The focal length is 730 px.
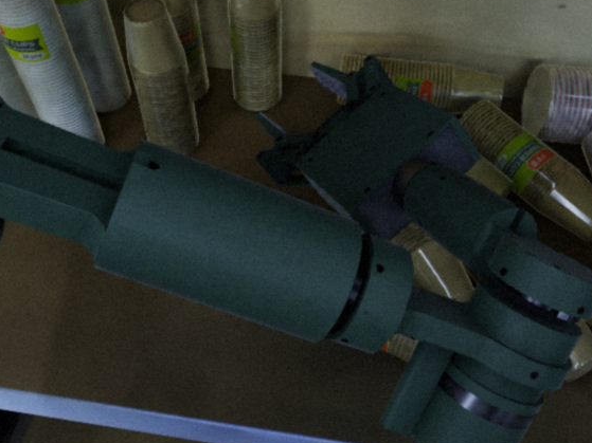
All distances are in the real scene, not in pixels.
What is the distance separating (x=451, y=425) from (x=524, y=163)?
37.1 cm

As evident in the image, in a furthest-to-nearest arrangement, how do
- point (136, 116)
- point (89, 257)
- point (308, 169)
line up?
point (136, 116) → point (89, 257) → point (308, 169)

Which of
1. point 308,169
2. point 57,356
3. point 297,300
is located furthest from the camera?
point 57,356

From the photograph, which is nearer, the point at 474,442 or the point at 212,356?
the point at 474,442

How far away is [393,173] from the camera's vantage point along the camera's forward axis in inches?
18.25

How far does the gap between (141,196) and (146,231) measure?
1.5 centimetres

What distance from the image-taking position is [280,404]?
1.919 ft

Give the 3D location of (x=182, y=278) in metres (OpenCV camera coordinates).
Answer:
(-0.049, 0.025, 0.316)

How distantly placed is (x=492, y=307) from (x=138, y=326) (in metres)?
0.360

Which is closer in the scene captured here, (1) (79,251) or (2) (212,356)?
(2) (212,356)

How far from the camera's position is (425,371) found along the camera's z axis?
1.212 feet

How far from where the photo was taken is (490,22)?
71.6 cm

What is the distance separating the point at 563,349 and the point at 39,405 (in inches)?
17.21

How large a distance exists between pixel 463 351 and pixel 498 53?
18.70 inches

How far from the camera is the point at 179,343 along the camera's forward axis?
0.616 metres

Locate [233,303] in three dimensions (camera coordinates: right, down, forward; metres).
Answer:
(-0.028, 0.037, 0.325)

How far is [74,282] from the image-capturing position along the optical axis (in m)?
0.651

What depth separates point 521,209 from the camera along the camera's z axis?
395 millimetres

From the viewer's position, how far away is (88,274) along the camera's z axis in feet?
2.152

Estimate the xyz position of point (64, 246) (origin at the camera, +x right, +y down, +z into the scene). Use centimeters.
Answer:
(-21.5, 2.4, 67.3)

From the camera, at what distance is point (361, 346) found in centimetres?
34.5

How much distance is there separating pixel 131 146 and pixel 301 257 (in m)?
0.469

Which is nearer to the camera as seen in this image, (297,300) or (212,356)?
(297,300)
